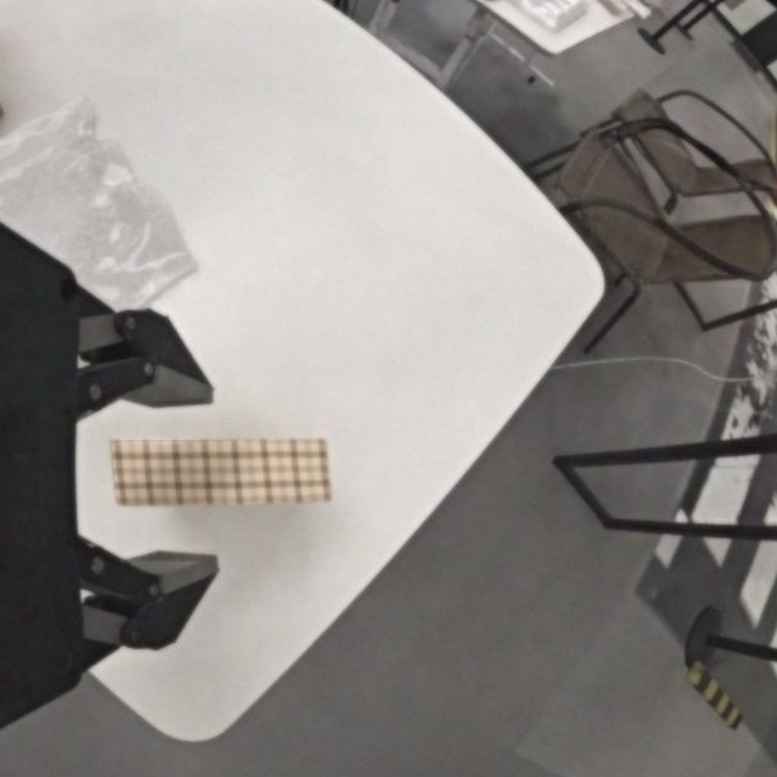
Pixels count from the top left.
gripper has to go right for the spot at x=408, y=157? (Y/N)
Y
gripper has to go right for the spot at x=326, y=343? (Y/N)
Y
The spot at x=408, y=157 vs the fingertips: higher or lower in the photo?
higher
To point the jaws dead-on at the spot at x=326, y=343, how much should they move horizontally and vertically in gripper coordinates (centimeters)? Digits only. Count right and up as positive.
1.4, 9.9
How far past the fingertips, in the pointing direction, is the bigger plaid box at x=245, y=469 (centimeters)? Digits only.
4.1
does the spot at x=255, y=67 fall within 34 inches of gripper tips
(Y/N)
Y
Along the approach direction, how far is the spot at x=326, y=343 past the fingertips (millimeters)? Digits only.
160
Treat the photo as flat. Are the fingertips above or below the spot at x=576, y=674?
above
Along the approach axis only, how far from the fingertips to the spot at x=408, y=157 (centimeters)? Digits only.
19.0
